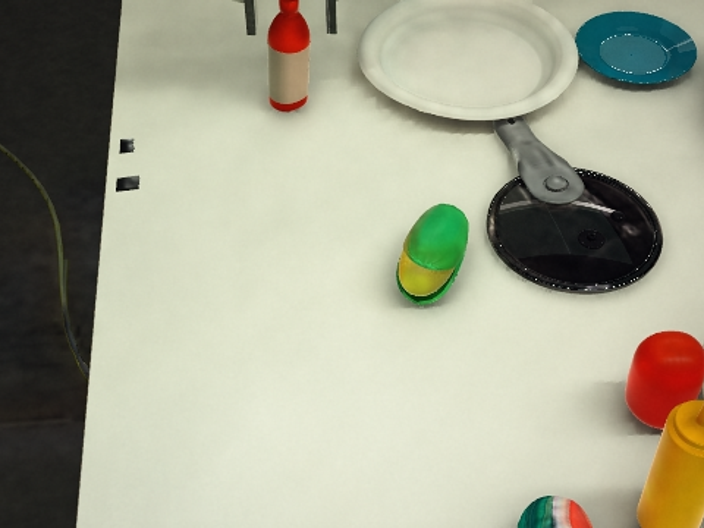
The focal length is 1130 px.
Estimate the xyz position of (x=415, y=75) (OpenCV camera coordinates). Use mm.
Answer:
(52, -153, 917)

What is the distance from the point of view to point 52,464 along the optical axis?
5.152 ft

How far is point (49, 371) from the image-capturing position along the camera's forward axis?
5.522ft

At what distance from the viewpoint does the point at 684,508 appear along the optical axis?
0.594 m

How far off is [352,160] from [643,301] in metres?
0.239

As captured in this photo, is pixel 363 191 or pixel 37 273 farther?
pixel 37 273

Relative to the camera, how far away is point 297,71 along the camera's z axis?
2.813ft

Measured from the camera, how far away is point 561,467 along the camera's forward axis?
66.0cm

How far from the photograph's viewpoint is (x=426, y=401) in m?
0.692

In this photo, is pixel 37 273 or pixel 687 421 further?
pixel 37 273

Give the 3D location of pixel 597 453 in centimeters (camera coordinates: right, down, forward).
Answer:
(14.5, 11.2, 66.6)

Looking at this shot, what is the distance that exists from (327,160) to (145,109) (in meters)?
0.157

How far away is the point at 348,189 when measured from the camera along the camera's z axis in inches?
32.47

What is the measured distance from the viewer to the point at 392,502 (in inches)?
25.31

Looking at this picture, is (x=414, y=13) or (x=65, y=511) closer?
(x=414, y=13)

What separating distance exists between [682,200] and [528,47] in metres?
0.206

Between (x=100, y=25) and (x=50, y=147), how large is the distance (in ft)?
1.261
